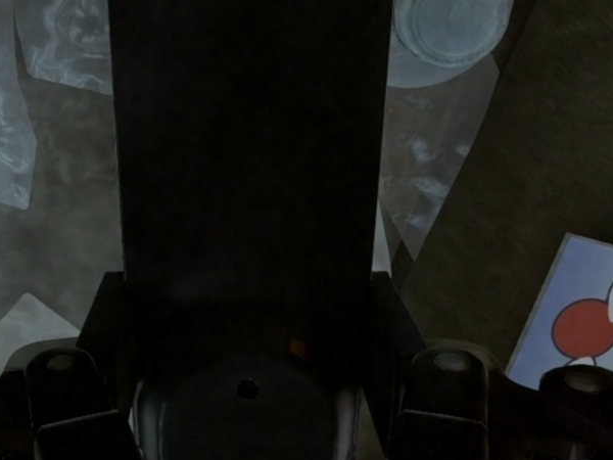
**Question:** depth check: the surface at (x=307, y=418) vs the dark flat bar at (x=244, y=28), which is farther
**Answer:** the surface at (x=307, y=418)

**Question:** Is the surface at (x=311, y=117) or the surface at (x=558, y=93) the nearer one?
**Answer:** the surface at (x=311, y=117)

**Question:** For this image, determine the depth of the surface at (x=254, y=63).
**Answer:** 133 millimetres

**Question:** Between the dark flat bar at (x=244, y=28) and the surface at (x=229, y=176), what's the distance?
**Answer:** 27 millimetres

**Question:** What is the distance between the camera and the surface at (x=583, y=332)?
**Answer:** 308 millimetres

**Question:** At what distance from the camera does the surface at (x=229, y=176) appear?
**Answer:** 141 millimetres

**Question:** I need the actual distance from the surface at (x=583, y=332) to the surface at (x=307, y=418), not the on-screen one.
**Answer:** 183 millimetres

**Question:** In this picture, how far from the camera is the surface at (x=601, y=178)?
**Answer:** 326 millimetres

